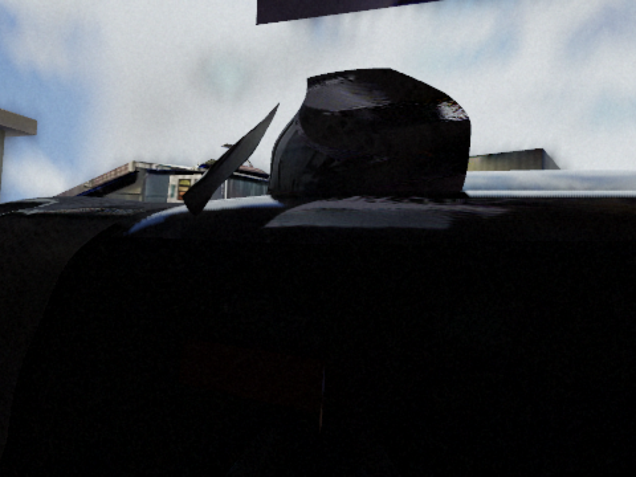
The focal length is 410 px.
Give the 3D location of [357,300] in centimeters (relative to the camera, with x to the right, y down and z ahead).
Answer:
(1.2, 1.9, 12.8)

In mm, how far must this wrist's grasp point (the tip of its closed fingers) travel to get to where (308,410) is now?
29

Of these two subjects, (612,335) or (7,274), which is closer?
(612,335)

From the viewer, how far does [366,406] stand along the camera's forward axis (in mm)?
123

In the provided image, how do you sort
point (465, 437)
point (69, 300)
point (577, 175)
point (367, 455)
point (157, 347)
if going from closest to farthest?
point (367, 455)
point (465, 437)
point (157, 347)
point (69, 300)
point (577, 175)

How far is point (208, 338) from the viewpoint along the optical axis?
0.491 ft

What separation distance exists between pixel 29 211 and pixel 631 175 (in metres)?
1.20

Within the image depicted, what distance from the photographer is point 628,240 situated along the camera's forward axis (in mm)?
102

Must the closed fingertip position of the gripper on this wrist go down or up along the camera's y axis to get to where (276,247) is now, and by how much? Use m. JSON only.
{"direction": "up", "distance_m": 0.049}

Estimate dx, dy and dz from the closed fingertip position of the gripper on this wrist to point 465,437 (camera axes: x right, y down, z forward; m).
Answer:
(0.041, 0.003, 0.011)

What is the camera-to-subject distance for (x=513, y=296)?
0.11 meters

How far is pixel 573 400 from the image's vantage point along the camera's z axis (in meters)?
0.10

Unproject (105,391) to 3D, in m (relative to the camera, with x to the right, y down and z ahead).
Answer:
(-0.086, 0.062, 0.168)

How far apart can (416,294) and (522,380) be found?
3.5 centimetres

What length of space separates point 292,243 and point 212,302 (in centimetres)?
3.7

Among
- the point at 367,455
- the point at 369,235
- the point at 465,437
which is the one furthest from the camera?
the point at 369,235

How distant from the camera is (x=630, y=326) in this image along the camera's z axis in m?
0.10

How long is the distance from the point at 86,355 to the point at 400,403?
0.436ft

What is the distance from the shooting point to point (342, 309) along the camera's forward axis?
0.13 m

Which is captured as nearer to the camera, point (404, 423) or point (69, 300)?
point (404, 423)

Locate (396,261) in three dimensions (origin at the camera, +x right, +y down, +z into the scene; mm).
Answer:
(24, 7, 124)

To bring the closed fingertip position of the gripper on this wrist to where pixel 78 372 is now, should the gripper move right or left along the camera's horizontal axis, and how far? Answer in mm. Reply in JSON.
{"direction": "left", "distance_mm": 100}

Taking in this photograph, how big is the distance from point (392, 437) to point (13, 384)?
16.7cm

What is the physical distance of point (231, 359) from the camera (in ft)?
0.47

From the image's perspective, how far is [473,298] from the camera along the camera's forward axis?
0.370ft

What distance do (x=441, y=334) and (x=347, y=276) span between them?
1.31 inches

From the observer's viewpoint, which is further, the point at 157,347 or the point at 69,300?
the point at 69,300
